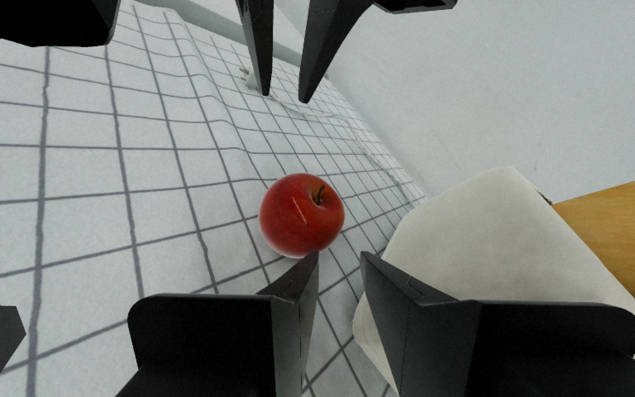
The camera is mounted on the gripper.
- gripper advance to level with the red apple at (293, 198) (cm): 3.7
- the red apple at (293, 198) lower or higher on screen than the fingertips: higher
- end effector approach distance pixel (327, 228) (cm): 4.0
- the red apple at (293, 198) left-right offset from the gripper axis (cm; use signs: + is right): -3.2
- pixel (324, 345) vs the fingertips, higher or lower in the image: lower
